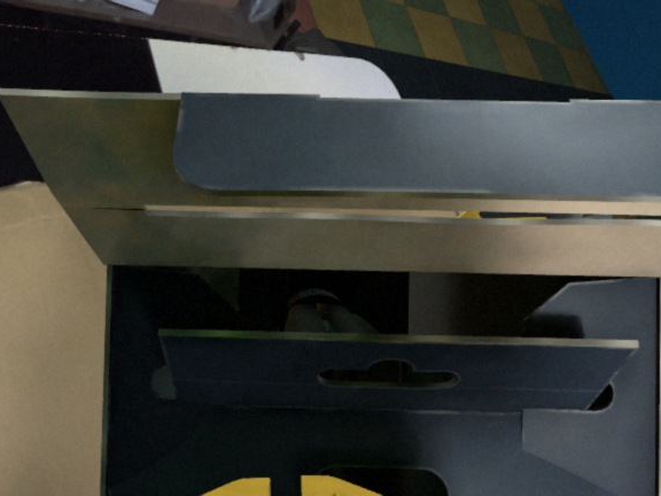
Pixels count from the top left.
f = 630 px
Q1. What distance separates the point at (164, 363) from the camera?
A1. The camera is 144 millimetres from the point at (164, 363).

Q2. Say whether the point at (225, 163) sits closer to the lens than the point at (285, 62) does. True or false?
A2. true

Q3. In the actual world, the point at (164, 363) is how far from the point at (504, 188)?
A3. Straight line: 93 millimetres.

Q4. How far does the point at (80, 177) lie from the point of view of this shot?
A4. Looks like 103 millimetres.

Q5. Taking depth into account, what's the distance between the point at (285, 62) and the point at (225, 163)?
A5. I get 762 millimetres.

